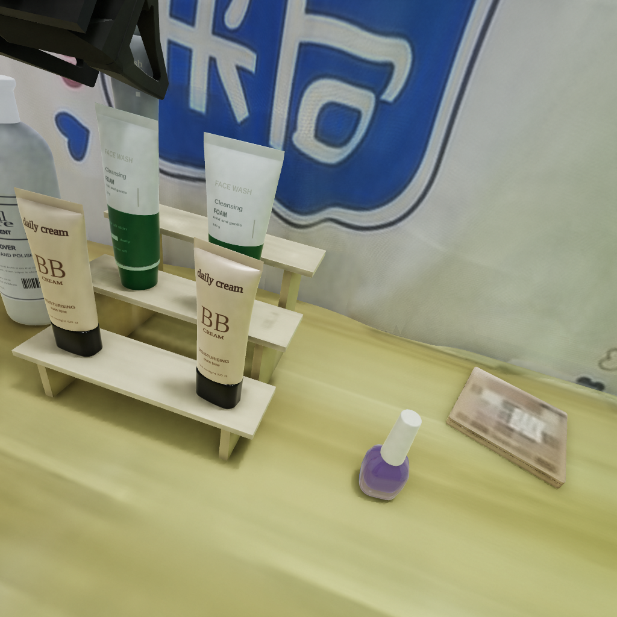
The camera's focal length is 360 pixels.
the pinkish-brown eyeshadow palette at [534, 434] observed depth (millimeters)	339
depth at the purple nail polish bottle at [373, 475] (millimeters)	253
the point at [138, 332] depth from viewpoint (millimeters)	369
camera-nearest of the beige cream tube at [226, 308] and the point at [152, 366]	beige cream tube at [226, 308]
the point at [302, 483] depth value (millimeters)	267
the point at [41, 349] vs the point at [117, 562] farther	point at [41, 349]
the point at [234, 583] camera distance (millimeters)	209
